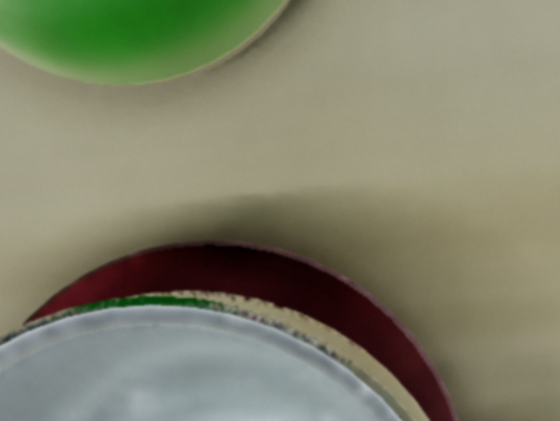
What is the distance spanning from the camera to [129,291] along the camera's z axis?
22.1cm

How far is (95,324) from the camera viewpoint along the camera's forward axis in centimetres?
15.2

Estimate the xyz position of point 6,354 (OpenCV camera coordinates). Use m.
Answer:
(-0.033, 0.017, 0.153)

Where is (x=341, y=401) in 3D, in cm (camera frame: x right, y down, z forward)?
(0.9, 2.9, 19.1)

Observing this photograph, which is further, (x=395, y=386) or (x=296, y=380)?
(x=296, y=380)

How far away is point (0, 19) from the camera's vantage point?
0.588ft

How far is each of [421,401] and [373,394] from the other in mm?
70

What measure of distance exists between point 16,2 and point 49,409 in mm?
63

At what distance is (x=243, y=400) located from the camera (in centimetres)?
19.8

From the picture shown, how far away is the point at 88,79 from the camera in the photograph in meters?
0.206

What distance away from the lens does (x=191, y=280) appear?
8.66 inches

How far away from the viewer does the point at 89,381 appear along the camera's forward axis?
192 millimetres

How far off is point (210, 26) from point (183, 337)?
0.154 feet

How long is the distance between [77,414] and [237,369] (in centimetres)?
2.5

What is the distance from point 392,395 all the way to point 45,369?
58 millimetres

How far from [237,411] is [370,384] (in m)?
0.056

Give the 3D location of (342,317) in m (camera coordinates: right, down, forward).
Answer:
(0.011, 0.018, 0.217)

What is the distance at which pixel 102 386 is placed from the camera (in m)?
0.194

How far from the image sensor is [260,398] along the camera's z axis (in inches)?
7.77
